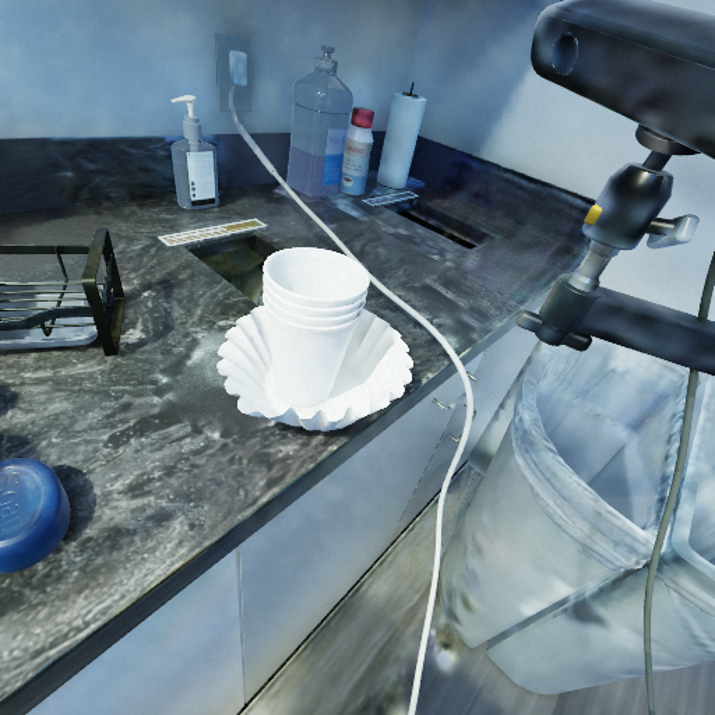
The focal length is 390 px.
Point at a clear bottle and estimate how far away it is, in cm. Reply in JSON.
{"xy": [314, 90], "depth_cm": 73.2}
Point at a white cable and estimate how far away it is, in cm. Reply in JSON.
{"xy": [238, 62], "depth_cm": 68.5}
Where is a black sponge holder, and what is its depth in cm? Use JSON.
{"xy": [97, 306], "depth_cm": 35.7}
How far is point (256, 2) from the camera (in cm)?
67.6
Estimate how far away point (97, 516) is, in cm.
28.1
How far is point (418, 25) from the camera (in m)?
0.962
